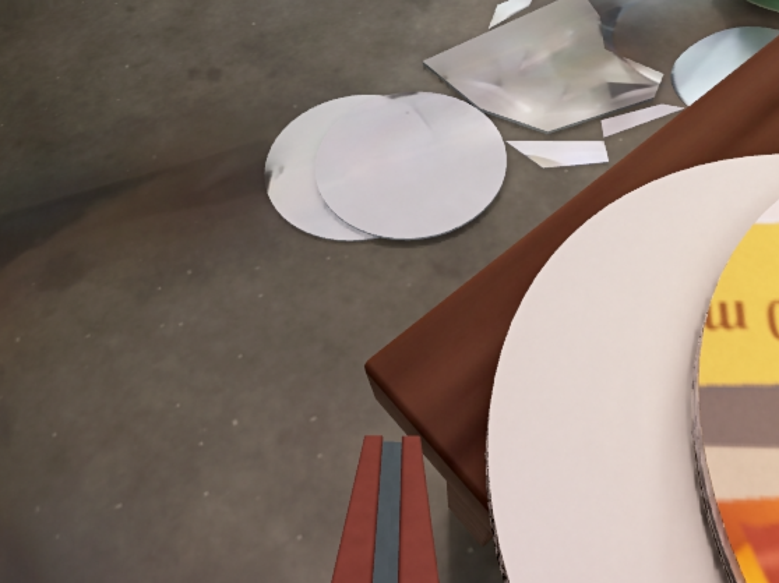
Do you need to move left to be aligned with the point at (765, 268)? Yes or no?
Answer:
no
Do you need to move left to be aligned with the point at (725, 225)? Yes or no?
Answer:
no
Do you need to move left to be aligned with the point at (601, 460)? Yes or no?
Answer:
no
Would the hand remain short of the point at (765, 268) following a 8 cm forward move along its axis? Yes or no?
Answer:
no
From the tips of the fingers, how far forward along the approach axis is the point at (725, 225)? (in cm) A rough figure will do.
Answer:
7 cm
